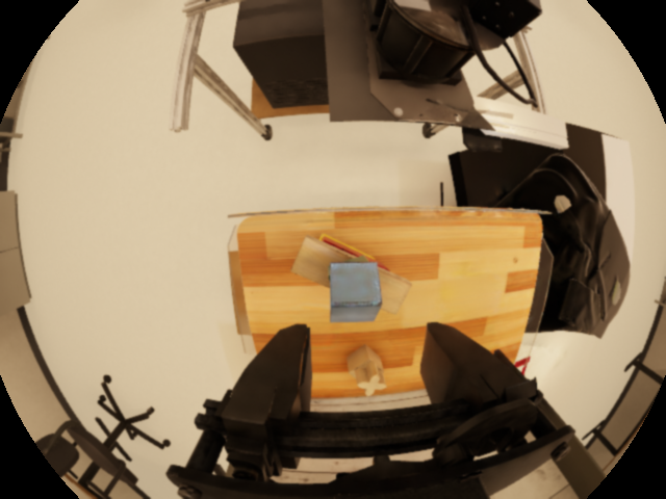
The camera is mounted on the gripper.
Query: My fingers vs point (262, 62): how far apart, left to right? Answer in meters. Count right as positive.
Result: -0.134
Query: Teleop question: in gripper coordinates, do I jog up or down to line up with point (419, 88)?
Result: up
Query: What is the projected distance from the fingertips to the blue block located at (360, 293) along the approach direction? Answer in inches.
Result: 1.8
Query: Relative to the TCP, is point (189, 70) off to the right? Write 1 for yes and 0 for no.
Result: 0
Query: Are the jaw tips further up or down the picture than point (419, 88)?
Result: down
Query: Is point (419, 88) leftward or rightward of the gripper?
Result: right
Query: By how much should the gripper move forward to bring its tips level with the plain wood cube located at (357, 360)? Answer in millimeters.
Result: 147
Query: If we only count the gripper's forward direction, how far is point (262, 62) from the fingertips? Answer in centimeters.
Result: 29.5
